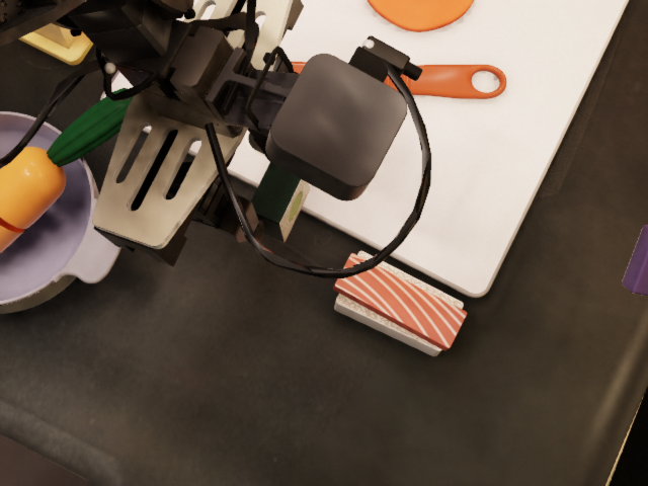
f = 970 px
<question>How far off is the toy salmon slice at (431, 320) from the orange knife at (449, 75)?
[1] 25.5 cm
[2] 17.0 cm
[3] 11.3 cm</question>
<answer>2</answer>
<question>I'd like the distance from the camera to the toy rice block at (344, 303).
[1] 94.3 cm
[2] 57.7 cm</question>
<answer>2</answer>
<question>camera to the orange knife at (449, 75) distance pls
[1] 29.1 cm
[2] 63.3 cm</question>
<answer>2</answer>
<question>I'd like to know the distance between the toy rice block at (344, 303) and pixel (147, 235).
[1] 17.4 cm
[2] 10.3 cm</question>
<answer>1</answer>
